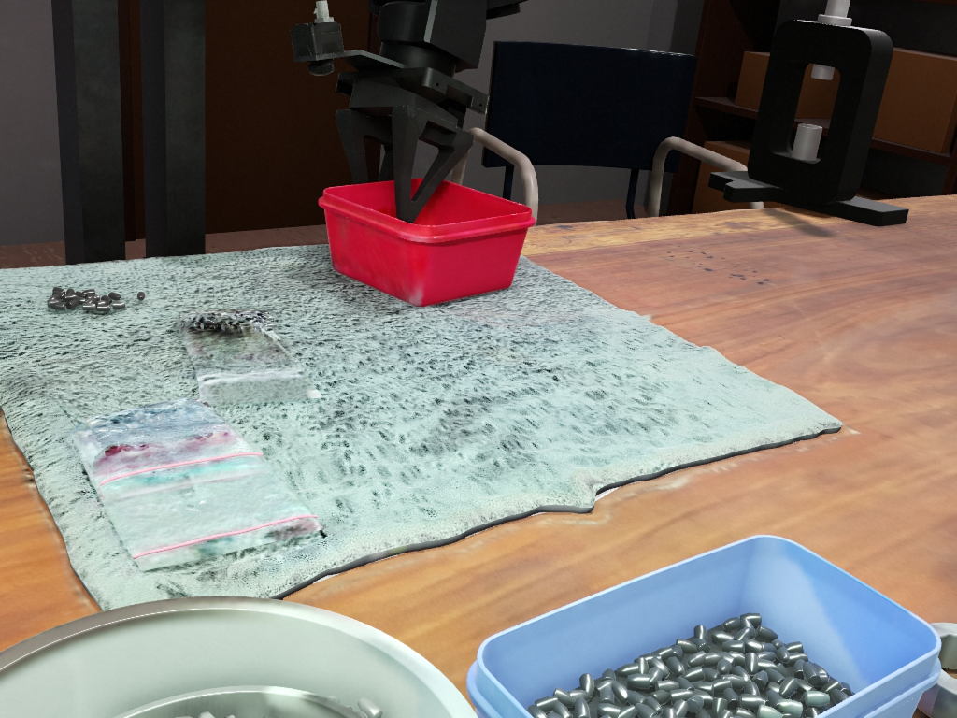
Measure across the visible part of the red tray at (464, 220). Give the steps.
Actual size ≈ 13.5 cm
Edges: (328, 243), (523, 243)
Apparent size = 523 - 328 = 195 px
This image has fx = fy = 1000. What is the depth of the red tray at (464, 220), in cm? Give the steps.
Depth = focal length * actual size / apparent size = 1000 * 13.5 / 195 = 69.2 cm
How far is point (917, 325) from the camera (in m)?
0.751
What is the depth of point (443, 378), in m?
0.555
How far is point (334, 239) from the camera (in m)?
0.694
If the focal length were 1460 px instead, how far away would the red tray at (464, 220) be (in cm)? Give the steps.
Depth = focal length * actual size / apparent size = 1460 * 13.5 / 195 = 101.1 cm
